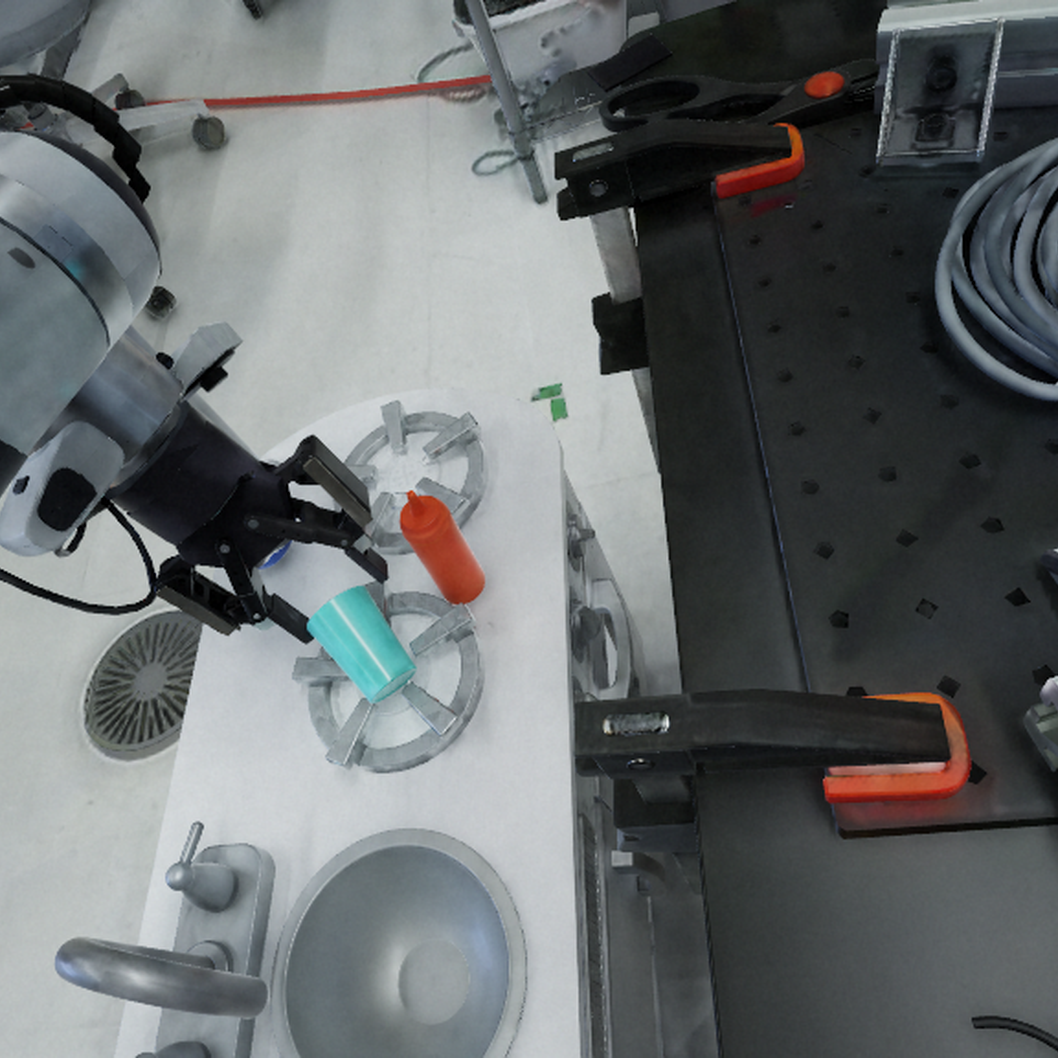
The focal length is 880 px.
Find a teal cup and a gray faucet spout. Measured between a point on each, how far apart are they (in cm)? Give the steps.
Teal cup: at (349, 632), depth: about 58.0 cm
Gray faucet spout: at (157, 987), depth: about 40.5 cm
Difference across the image: about 15.4 cm
Depth difference = 58.0 - 40.5 = 17.5 cm
Distance = sqrt(difference across the image^2 + depth difference^2) = sqrt(15.4^2 + 17.5^2) = 23.3 cm
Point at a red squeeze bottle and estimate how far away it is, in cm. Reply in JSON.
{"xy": [467, 574], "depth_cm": 61.8}
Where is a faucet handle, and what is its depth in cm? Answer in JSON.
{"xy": [221, 891], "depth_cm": 55.2}
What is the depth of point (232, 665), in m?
0.682
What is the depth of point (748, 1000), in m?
0.244
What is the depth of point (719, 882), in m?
0.261
